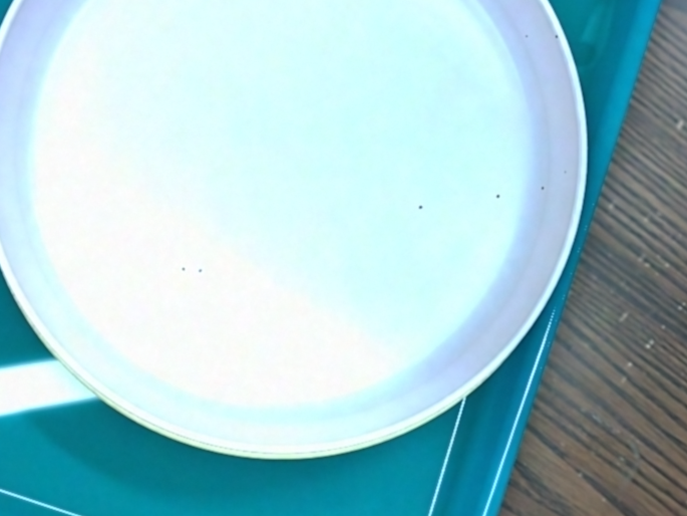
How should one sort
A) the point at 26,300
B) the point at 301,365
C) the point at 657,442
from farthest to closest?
the point at 657,442 > the point at 301,365 > the point at 26,300

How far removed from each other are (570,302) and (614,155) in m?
0.05

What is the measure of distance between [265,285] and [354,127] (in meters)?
0.06

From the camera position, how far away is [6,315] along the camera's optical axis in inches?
13.90

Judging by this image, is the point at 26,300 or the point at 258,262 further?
the point at 258,262

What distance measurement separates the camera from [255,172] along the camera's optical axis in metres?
0.34

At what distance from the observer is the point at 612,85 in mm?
358

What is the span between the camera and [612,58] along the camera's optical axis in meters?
0.36

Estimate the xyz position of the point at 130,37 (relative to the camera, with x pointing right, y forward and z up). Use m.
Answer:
(-0.068, 0.345, 0.070)

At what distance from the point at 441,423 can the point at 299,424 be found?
0.05m

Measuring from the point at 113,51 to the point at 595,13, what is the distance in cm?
16.3

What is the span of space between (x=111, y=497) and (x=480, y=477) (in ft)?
0.40

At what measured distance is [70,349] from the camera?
32.3 cm

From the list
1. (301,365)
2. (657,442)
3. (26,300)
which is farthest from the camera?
(657,442)

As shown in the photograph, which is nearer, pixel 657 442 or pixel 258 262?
pixel 258 262

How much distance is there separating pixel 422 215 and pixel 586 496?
112 mm

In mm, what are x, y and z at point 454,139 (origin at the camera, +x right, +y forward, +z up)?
(36, 349, 38)

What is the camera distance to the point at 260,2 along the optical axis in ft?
1.14

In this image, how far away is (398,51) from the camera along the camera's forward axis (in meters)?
0.35

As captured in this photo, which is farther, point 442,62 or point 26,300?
point 442,62

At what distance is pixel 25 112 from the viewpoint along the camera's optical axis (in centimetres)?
33.9

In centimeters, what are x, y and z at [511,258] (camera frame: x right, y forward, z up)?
(5.4, 34.7, 0.0)

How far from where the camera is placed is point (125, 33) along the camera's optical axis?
1.130ft
